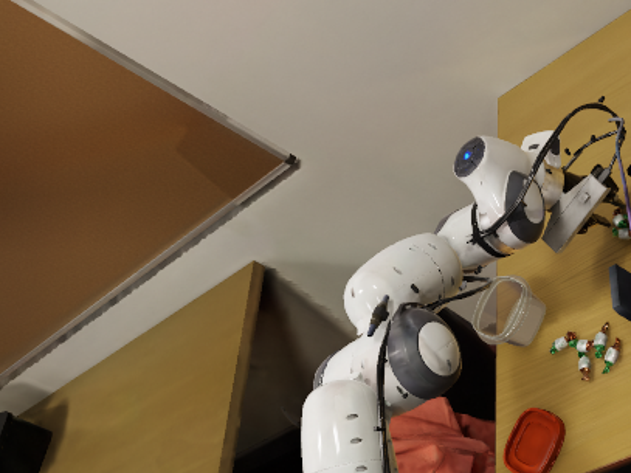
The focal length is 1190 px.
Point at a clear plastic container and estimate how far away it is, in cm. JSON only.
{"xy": [501, 303], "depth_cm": 211.2}
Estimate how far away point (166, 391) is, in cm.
301.2
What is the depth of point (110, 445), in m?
3.102
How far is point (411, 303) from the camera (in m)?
1.491
